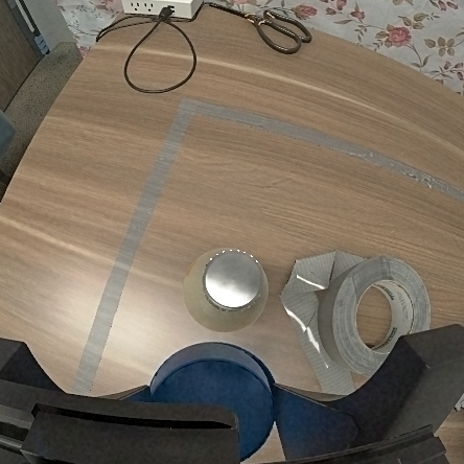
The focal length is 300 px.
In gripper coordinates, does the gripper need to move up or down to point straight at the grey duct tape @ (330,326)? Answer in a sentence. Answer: In the gripper's frame, the vertical direction toward the grey duct tape @ (330,326) is down.
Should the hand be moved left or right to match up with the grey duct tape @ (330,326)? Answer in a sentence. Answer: Relative to my fingers, the grey duct tape @ (330,326) is on my right.
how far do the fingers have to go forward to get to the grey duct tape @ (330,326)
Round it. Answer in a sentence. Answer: Measured along the approach axis, the fingertips are short of the grey duct tape @ (330,326) by 5 in.
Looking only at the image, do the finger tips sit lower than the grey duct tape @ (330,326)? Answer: Yes.
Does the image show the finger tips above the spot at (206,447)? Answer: Yes.
